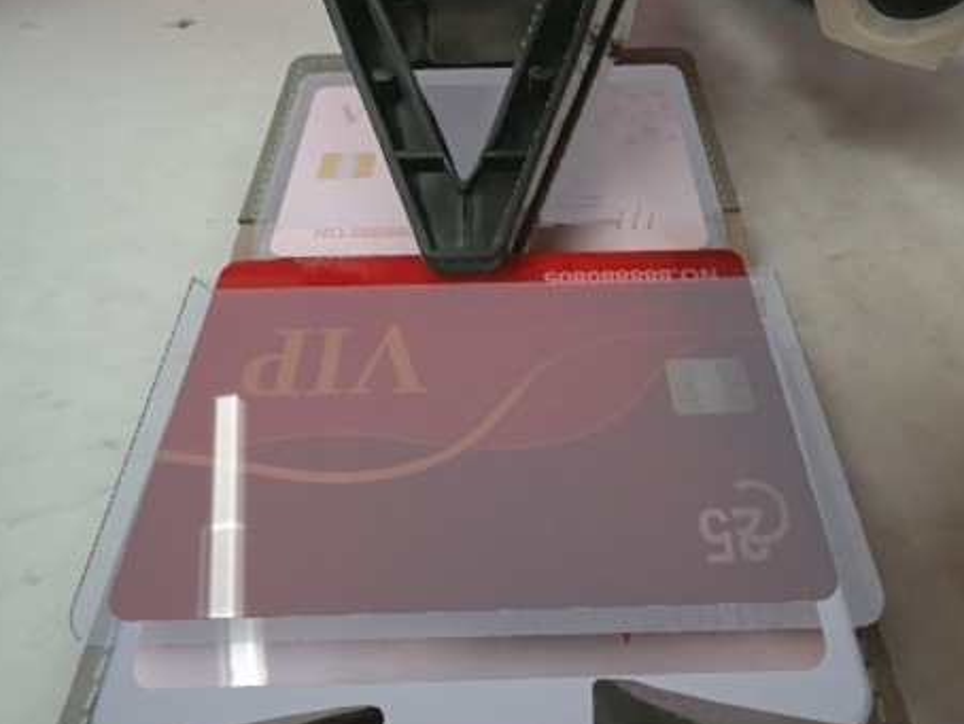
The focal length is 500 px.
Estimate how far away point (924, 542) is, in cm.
7.7
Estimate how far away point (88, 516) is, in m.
0.082
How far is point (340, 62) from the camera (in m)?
0.129
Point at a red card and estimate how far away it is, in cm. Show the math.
Pixel: (699, 268)
Opposite edges: (218, 275), (744, 262)
Apparent span = √((744 − 218)² + (275 − 262)²) = 526 px
Physical span ≈ 8.6 cm
Distance from the camera = focal length × physical span ÷ apparent span = 500 × 8.6 ÷ 526 = 8.2 cm
